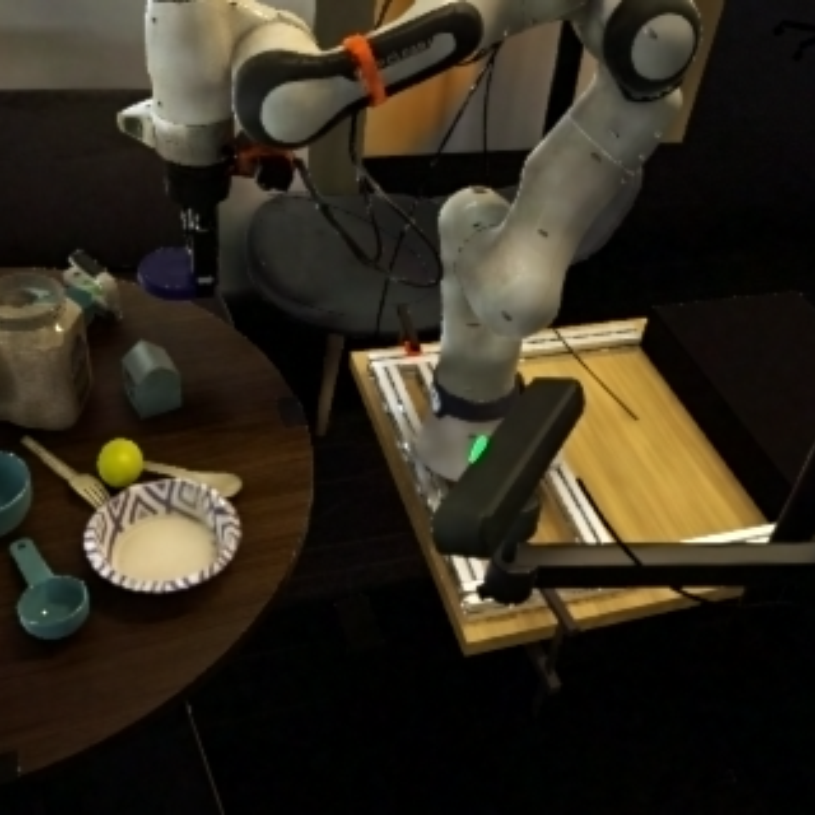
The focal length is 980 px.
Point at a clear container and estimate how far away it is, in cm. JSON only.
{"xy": [44, 360], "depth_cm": 105.4}
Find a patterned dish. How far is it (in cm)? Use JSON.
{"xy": [166, 538], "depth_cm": 102.7}
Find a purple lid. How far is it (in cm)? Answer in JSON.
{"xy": [164, 271], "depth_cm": 117.4}
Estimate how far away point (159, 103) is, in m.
1.02
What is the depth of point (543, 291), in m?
1.16
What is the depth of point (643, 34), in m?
1.00
